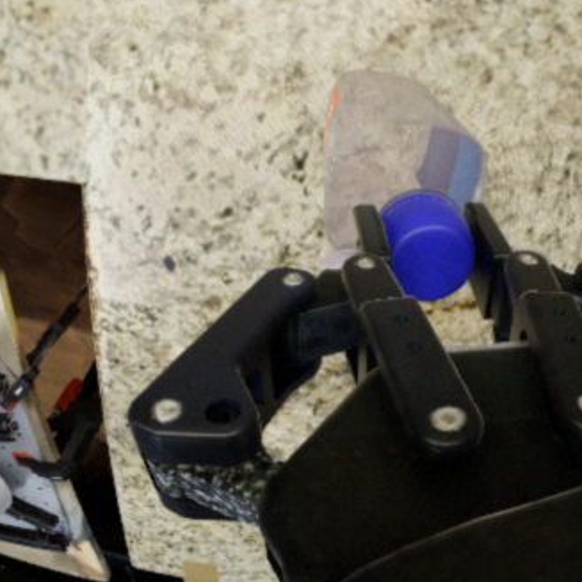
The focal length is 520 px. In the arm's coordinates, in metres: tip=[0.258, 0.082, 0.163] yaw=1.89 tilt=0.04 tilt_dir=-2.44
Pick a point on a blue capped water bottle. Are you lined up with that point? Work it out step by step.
Blue capped water bottle: at (379, 125)
Spot straight below the gripper: (378, 130)
Error right in the picture ~ -0.011 m
Error up in the picture ~ 0.031 m
Picture right, in the arm's axes = (cos(yaw), sin(yaw)) = (cos(1.89), sin(1.89)) = (-0.314, 0.949)
Picture up, in the arm's axes = (-sin(yaw), cos(yaw)) = (-0.949, -0.314)
Move = error right * picture right + error up * picture up = -0.011 * (-0.314, 0.949) + 0.031 * (-0.949, -0.314) = (-0.026, -0.020) m
Goal = tip + move = (0.258, 0.082) + (-0.026, -0.020) = (0.232, 0.062) m
Length of the move = sqrt((-0.026)**2 + (-0.020)**2) = 0.033 m
Lined up (within 0.02 m)? 0.033 >= 0.02, so no
